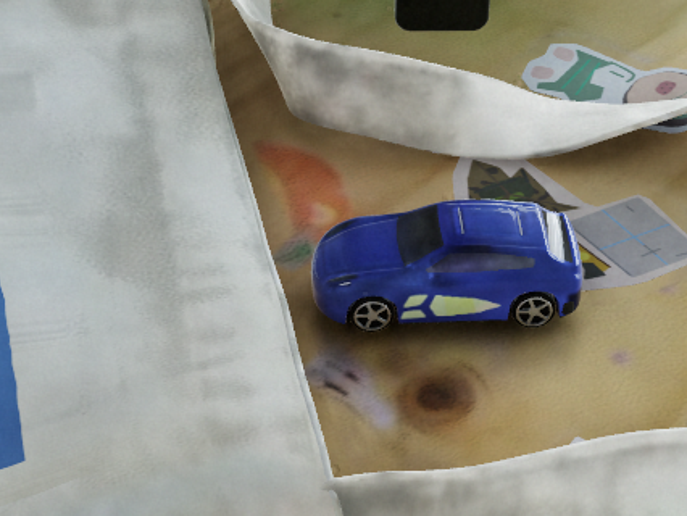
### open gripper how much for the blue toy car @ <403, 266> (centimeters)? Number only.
3.1

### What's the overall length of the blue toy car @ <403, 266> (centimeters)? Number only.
6.9

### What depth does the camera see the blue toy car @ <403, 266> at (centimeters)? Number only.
54.2

